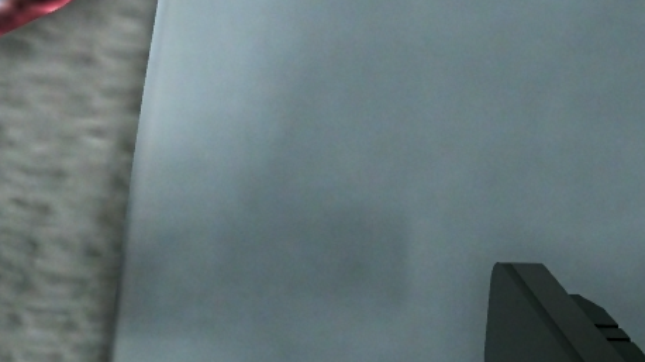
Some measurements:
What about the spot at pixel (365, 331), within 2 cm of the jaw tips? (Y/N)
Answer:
N.
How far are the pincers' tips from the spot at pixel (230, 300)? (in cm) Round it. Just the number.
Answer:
2
